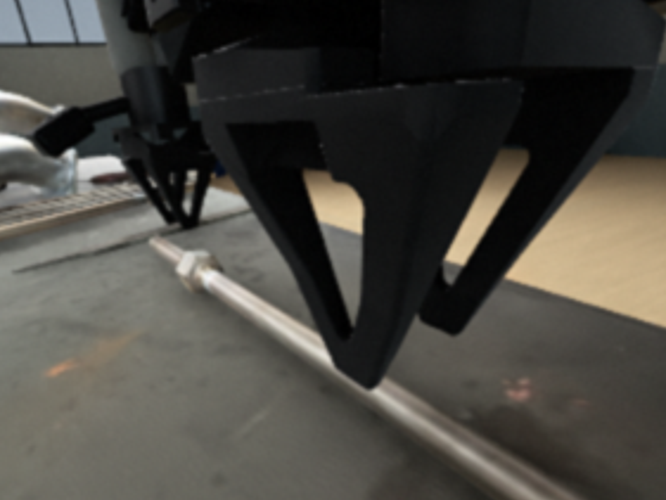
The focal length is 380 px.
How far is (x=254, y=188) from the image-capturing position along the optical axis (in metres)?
0.089

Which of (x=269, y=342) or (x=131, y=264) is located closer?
(x=269, y=342)

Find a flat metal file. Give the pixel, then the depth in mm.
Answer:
(105, 245), 326 mm

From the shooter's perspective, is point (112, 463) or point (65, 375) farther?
point (65, 375)

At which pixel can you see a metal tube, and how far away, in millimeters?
(418,418), 116 millimeters

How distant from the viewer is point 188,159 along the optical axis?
334 millimetres

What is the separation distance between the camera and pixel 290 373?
163 millimetres

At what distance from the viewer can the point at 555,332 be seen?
19.2 cm

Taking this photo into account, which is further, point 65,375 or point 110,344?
point 110,344

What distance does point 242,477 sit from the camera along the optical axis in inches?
4.48

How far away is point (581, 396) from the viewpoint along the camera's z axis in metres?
0.151

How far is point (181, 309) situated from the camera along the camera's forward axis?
219 mm

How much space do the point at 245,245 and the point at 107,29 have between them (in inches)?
7.85

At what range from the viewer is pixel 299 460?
0.395 feet

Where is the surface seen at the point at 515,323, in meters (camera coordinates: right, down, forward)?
(0.089, 0.038, 0.200)

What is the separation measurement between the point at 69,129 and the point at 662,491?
1.241 feet

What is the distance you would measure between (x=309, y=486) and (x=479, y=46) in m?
0.119

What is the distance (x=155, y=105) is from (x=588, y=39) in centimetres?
33.2

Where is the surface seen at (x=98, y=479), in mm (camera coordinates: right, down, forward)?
(-79, 76, 111)
